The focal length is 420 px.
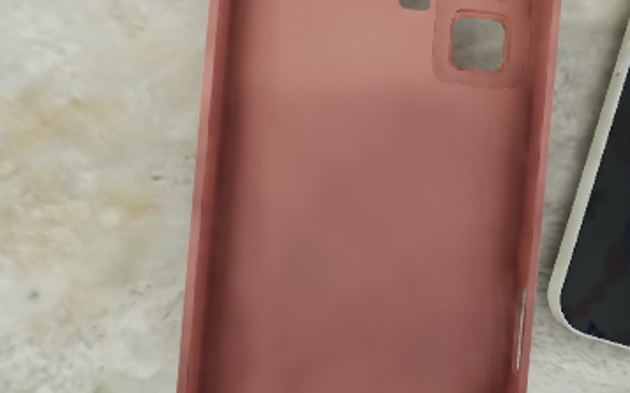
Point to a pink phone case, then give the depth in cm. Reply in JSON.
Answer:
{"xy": [325, 279], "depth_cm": 9.7}

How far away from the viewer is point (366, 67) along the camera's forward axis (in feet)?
0.32

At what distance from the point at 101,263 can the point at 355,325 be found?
8.4cm

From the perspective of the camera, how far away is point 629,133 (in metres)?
0.11

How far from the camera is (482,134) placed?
93 mm

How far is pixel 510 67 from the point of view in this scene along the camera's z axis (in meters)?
0.09

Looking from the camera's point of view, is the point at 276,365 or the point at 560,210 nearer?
the point at 276,365

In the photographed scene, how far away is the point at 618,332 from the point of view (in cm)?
11.0

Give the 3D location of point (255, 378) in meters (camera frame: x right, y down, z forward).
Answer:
(-0.012, 0.042, 0.099)

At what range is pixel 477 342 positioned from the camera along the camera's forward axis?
0.303 feet

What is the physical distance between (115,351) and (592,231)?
147 mm

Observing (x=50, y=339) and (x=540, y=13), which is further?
(x=50, y=339)

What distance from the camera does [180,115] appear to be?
13.7 cm

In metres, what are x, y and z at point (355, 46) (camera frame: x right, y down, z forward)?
(0.011, -0.034, 0.097)

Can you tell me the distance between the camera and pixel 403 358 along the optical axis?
94 millimetres

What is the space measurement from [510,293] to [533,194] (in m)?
0.02
